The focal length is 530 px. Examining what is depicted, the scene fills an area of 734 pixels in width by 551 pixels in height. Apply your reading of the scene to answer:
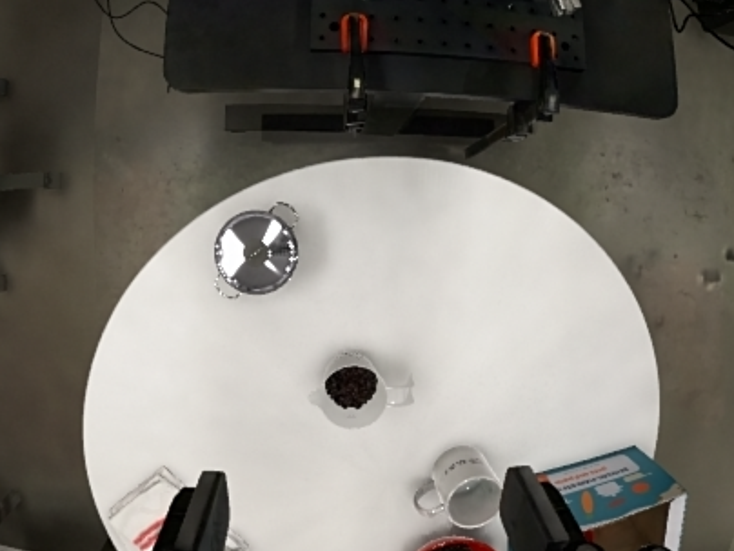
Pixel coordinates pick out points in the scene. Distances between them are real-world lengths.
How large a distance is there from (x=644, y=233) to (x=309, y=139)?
1047 millimetres

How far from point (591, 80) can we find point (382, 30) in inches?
9.65

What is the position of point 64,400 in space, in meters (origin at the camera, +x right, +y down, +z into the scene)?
(-0.922, 0.396, 1.402)

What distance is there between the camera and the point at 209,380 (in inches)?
27.01

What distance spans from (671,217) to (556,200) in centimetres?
42.5

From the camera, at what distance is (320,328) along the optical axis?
690 millimetres

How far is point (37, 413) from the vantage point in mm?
1400

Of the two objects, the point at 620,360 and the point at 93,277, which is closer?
the point at 620,360

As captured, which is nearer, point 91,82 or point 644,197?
point 91,82

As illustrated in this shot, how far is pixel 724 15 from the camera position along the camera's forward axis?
1.223 metres

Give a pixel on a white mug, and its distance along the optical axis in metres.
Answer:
[462,466], 0.666 metres

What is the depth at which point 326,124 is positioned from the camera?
130.5 cm

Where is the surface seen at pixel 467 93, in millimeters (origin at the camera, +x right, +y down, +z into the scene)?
(108, -191, 527)

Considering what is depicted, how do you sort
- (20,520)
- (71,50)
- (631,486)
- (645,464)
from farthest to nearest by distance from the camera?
(20,520) → (71,50) → (645,464) → (631,486)

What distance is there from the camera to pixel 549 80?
488mm

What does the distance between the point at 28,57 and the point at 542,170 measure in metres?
1.575

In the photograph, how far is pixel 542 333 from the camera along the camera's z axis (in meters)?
0.717

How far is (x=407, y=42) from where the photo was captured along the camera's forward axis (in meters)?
0.504
